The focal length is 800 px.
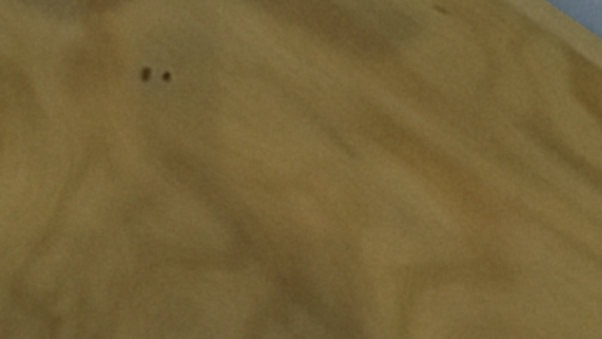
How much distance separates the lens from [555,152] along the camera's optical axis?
26.8cm

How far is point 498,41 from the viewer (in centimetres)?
29.5

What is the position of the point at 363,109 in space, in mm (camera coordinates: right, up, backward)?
(21, 20, -274)

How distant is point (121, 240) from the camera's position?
0.241 meters

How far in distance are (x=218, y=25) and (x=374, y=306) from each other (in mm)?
121

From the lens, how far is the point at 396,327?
0.229 meters

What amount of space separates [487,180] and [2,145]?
15.8 centimetres

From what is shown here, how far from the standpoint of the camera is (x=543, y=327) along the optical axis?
0.232 metres

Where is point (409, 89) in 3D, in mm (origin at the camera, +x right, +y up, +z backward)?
(37, 27, -280)

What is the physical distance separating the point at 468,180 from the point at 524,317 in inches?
1.90

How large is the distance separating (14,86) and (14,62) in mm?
11

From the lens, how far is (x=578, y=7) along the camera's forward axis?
0.300 meters

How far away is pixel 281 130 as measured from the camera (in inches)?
10.53

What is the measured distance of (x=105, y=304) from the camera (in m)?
0.228

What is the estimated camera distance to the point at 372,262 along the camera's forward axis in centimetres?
24.1

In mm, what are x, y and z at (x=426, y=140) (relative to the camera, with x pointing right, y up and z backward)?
(41, 9, -268)
